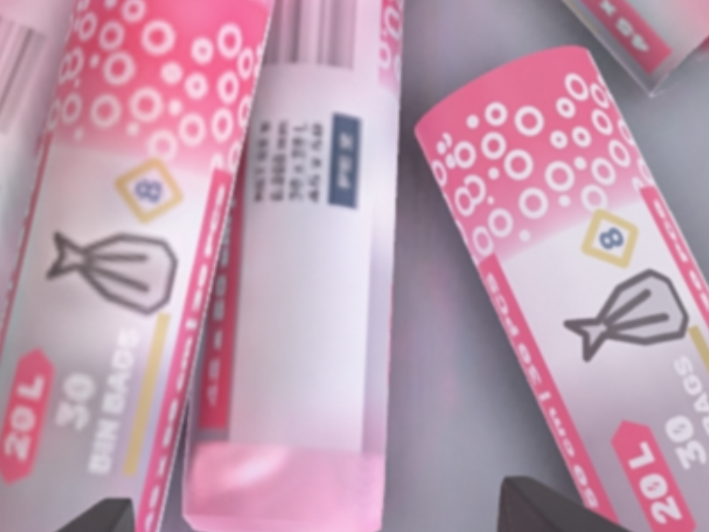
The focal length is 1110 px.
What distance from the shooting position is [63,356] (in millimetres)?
147

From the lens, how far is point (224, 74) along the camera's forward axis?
0.507 ft

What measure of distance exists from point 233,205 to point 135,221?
1.9cm

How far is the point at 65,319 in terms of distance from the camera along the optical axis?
14.7 centimetres

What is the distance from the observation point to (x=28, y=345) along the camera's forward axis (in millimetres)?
148

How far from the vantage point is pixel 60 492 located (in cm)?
14.6

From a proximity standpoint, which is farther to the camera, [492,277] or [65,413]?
[492,277]

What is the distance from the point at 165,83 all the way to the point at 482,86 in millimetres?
47

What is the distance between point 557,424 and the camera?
164 mm

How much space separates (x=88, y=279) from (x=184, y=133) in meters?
0.024

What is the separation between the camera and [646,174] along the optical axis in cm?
16.7

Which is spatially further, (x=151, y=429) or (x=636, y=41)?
(x=636, y=41)

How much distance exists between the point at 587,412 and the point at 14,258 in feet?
0.275

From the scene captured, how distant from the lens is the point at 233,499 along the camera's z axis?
15.1cm

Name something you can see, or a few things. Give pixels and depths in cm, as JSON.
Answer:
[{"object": "labelled roll", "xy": [303, 149], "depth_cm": 16.2}]

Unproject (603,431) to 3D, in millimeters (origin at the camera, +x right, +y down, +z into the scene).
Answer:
(34, 23, 157)

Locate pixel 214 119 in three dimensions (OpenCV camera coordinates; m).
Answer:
(-0.020, -0.020, 0.154)
